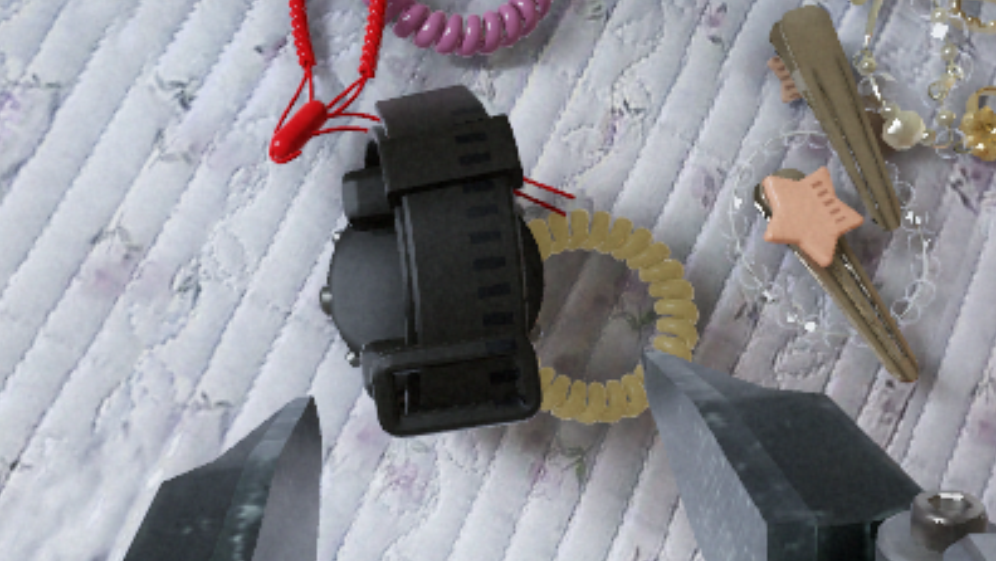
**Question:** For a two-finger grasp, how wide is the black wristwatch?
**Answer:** 0.049 m

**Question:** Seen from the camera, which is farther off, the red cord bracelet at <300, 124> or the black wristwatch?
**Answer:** The red cord bracelet

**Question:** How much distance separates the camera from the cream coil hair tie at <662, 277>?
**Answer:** 0.226 m

